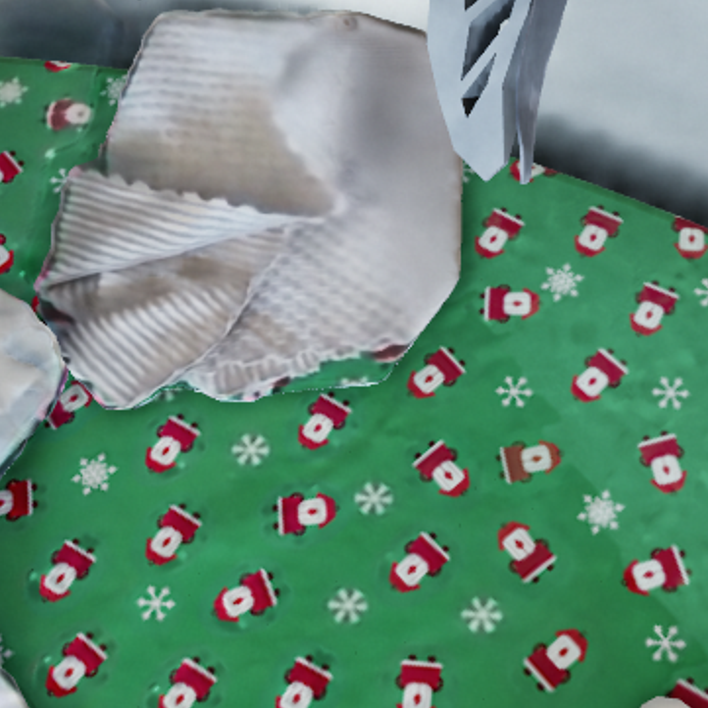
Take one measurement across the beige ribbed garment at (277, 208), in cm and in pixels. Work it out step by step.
Actual size ~ 15.7 cm
Opposite edges: (58, 208), (460, 208)
Size in the image = 460 - 58 = 402 px
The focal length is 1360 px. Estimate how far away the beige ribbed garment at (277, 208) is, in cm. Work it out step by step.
Distance = focal length * actual size / size in the image = 1360 * 15.7 / 402 = 53.1 cm
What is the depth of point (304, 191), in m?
0.52
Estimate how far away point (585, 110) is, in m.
0.54
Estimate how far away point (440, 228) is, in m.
0.51
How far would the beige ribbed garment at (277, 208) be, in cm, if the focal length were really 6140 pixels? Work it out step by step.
Distance = focal length * actual size / size in the image = 6140 * 15.7 / 402 = 239.8 cm
